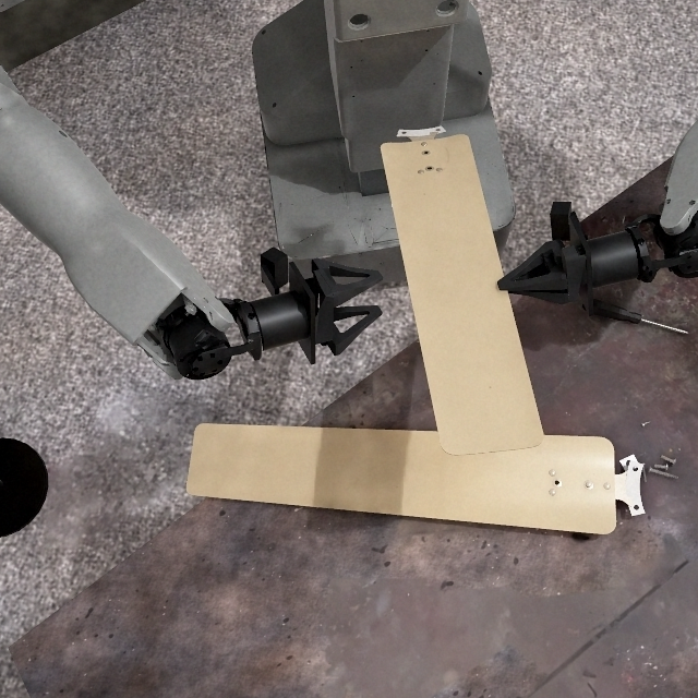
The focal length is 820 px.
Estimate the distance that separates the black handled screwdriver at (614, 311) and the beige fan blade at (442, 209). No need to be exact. about 29 cm
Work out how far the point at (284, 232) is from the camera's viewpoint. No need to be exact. about 170 cm
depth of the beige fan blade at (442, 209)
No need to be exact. about 109 cm
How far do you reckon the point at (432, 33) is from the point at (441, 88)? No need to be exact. about 15 cm
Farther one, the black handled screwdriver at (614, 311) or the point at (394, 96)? the point at (394, 96)
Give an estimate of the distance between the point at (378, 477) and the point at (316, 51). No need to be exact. about 92 cm
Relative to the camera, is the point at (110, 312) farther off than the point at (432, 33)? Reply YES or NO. NO
